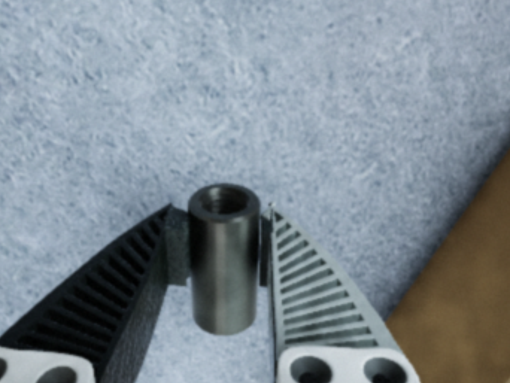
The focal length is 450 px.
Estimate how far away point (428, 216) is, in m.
0.160
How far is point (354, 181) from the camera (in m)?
0.154
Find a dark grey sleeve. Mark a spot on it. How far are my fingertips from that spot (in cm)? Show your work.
Where the fingertips would meet: pixel (250, 224), depth ~ 12.3 cm
Dark grey sleeve: pixel (213, 264), depth ~ 10.8 cm
Ahead = object depth - fingertip depth = 10.8 - 12.3 = -1.5 cm
Right of the fingertips ~ -0.9 cm
Down from the fingertips ~ 0.7 cm
Total distance = sqrt(ahead**2 + right**2 + down**2) = sqrt((-1.5)**2 + (-0.9)**2 + 0.7**2) = 1.9 cm
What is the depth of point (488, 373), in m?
0.125
